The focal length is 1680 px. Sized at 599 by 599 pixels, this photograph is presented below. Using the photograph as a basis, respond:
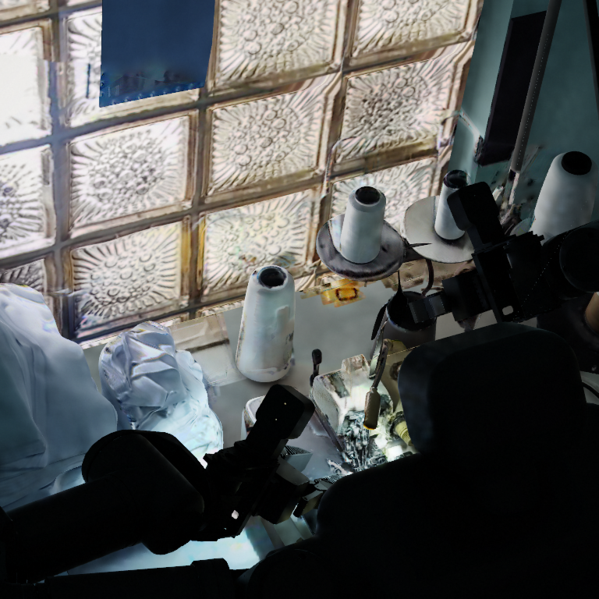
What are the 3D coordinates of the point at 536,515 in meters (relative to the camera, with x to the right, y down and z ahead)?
(0.223, 0.202, 1.578)

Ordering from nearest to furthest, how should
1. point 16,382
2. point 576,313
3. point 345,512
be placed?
1. point 345,512
2. point 16,382
3. point 576,313

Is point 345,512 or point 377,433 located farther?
point 377,433

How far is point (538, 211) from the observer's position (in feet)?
7.164

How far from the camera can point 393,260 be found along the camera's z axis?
2260 mm

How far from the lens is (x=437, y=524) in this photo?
1.566 m

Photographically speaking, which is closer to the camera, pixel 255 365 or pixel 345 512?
pixel 345 512

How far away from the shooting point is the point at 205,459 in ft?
5.806

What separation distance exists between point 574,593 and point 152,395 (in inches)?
26.54

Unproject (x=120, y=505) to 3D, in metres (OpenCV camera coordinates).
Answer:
(-0.176, 0.203, 1.655)

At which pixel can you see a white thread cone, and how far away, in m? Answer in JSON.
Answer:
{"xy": [368, 222], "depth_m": 2.188}

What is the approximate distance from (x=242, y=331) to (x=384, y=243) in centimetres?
23.3

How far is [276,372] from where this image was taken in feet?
7.365

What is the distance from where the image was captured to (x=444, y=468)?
63.60 inches

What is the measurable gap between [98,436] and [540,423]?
65.7 cm

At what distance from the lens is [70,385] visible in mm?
2007

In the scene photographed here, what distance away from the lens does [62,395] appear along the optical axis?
1.992 meters

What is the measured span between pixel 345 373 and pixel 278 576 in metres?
0.553
